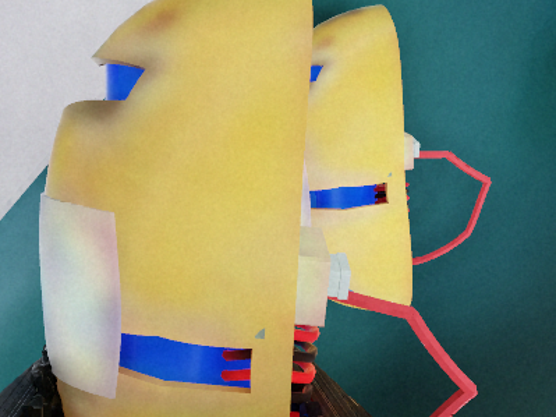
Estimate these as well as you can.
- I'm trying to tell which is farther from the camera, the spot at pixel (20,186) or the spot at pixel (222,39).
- I'd go with the spot at pixel (20,186).
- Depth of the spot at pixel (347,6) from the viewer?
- That's 172 millimeters.
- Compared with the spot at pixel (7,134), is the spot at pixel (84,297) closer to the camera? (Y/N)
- Y.
